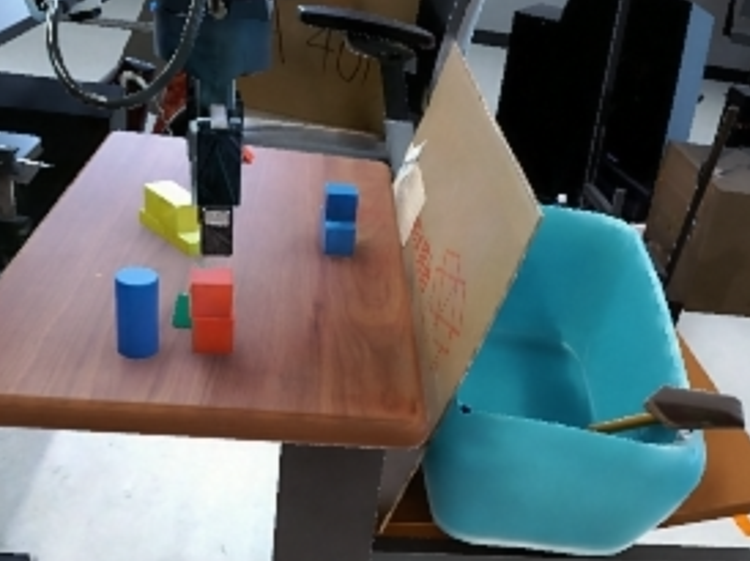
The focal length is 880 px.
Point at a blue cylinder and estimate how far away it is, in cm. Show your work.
Pixel: (127, 296)
Endpoints: (136, 268), (136, 357)
Apparent size = 357 - 268 = 89 px
Real size ≈ 6.5 cm
Depth = focal length * real size / apparent size = 880 * 6.5 / 89 = 64.3 cm
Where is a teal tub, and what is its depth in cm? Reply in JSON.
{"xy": [551, 403], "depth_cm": 94.5}
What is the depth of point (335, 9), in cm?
171.0
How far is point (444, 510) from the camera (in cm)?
71.5
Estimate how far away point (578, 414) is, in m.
0.938
